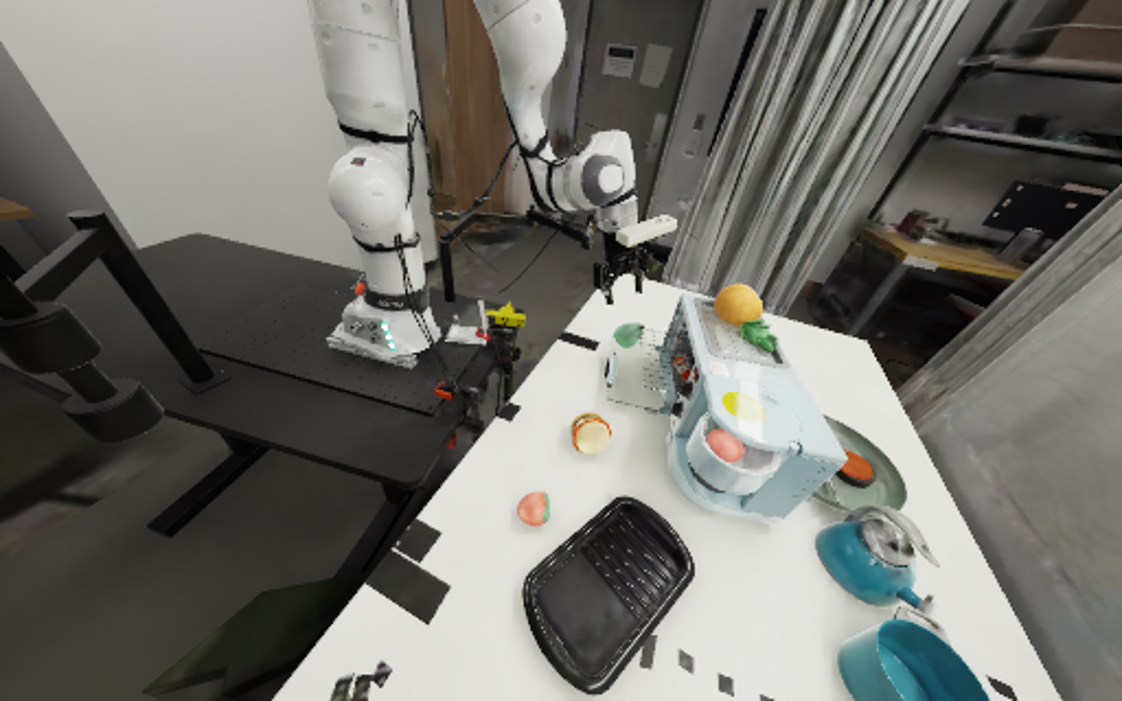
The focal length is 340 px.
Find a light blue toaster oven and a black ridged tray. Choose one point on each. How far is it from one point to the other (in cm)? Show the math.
Light blue toaster oven: pixel (794, 432), depth ≈ 50.0 cm
Black ridged tray: pixel (630, 590), depth ≈ 49.7 cm
Offset in the image plane ≈ 33.2 cm
Depth offset = 50.0 - 49.7 = 0.3 cm
Total distance = sqrt(offset in the image plane^2 + depth offset^2) = sqrt(33.2^2 + 0.3^2) = 33.2 cm
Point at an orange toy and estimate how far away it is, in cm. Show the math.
Location: (743, 312)
Edge pixels: (722, 289), (778, 345)
Apparent span = sqrt((778 - 722)^2 + (345 - 289)^2) = 79 px
Real span ≈ 16.3 cm
Depth = focal length * real span / apparent span = 340 * 16.3 / 79 = 70.2 cm
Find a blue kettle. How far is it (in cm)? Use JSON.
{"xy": [838, 546], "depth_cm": 54.5}
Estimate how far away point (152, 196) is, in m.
1.338
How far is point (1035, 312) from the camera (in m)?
0.953
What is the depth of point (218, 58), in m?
1.382
